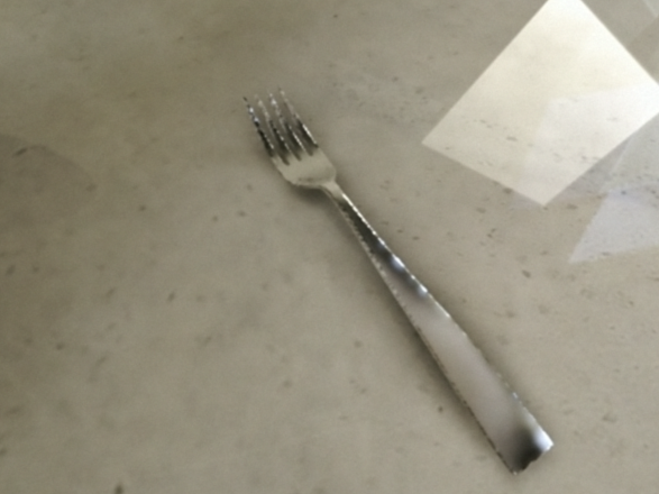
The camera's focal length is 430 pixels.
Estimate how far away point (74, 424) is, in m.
0.13
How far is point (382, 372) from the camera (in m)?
0.14
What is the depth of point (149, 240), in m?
0.18
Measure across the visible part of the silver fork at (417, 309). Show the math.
True size ≈ 19.0 cm
Edge pixels: (255, 99), (534, 461)
Size in the image = √((534 − 255)² + (461 − 99)²) = 457 px
